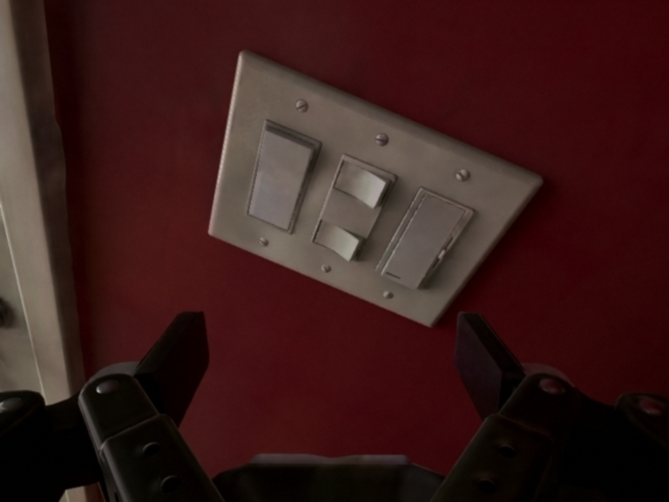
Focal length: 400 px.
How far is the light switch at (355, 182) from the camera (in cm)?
22.4
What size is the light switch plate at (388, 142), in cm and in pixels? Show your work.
Real size ≈ 16.8 cm
Edges: (223, 140), (489, 254)
Size in the image = √((489 − 223)² + (254 − 140)²) = 289 px
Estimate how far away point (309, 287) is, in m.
0.289
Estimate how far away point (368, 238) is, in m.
0.245
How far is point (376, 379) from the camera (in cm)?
33.0
